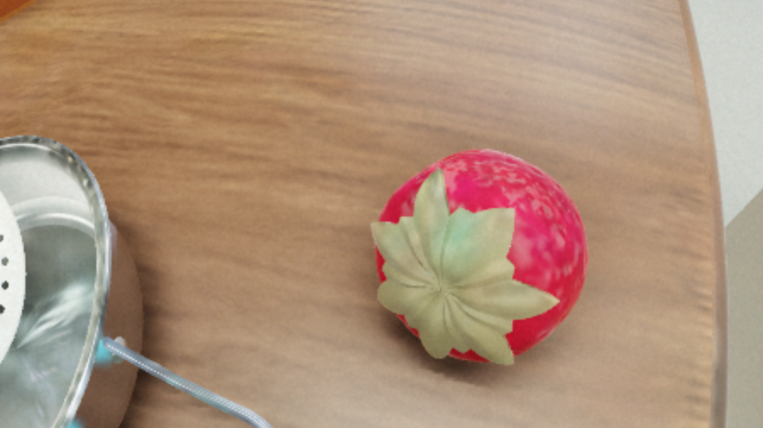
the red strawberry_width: 1.5 inches
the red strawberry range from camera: 3.2 inches
